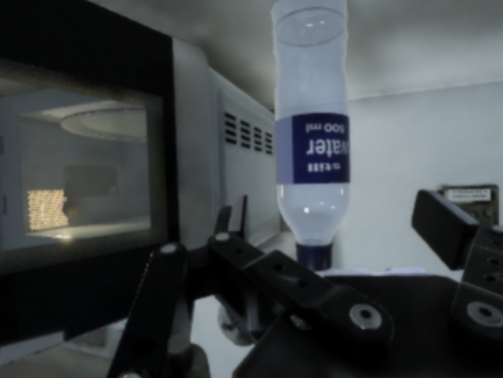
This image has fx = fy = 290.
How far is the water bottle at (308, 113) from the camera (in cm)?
22.6
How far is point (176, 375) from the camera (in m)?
0.069
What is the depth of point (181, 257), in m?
0.100
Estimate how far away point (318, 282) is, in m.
0.077
